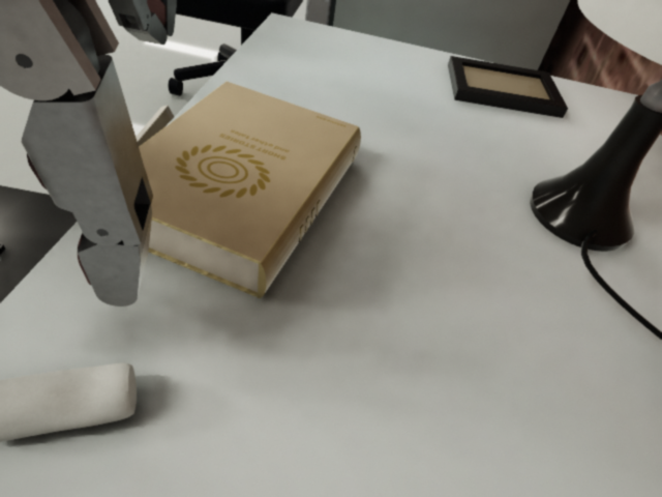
Prompt: What's the depth of the tan hardcover book seen at column 236, row 184 in this frame, in metres? Leave out the unit.
Response: 0.384

Prompt: Measure the straight-line distance from the tan hardcover book seen at column 236, row 184 to the point at column 339, row 170. Answer in metres. Leave out the unit.
Response: 0.107

Prompt: What's the camera depth reading for the table lamp seen at column 572, row 209, in metres? Leave out the unit.
Response: 0.451

Prompt: Does the camera see the point at column 579, row 436 from a shorter distance than the point at column 542, row 47? (yes/no)
Response: Yes

Prompt: What is the depth value of the point at column 217, row 427, in metres? Leave out the unit.
Response: 0.289

Prompt: Length of the straight line joining the point at column 579, row 436 and the table lamp seen at column 572, row 209, in metres? Leave out the unit.
Response: 0.224

Prompt: From where this photo was taken, how far away is the point at column 140, row 120, in metres? Leave out the unit.
Response: 1.762

Prompt: Distance, the point at column 140, row 120 to the point at column 542, row 47, in metres? Leave out the unit.
Response: 1.407

